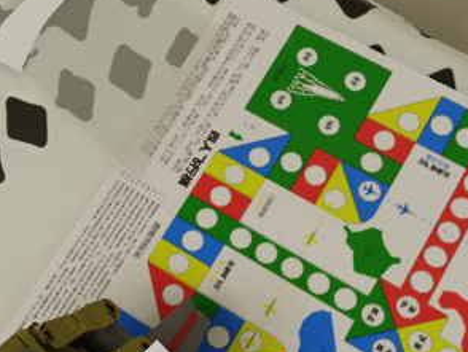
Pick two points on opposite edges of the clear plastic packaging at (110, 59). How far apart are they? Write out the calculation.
Actual span ~ 8.6 cm
Endpoints: (48, 19), (179, 105)
Apparent span = sqrt((179 - 48)**2 + (105 - 19)**2) = 157 px
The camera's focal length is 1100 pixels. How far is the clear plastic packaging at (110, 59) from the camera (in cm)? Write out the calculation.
Distance = focal length * actual span / apparent span = 1100 * 8.6 / 157 = 60.3 cm
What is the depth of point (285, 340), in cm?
50.7
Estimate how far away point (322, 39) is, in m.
0.57
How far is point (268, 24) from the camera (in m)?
0.58
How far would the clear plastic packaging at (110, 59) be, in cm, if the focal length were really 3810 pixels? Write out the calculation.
Distance = focal length * actual span / apparent span = 3810 * 8.6 / 157 = 208.7 cm
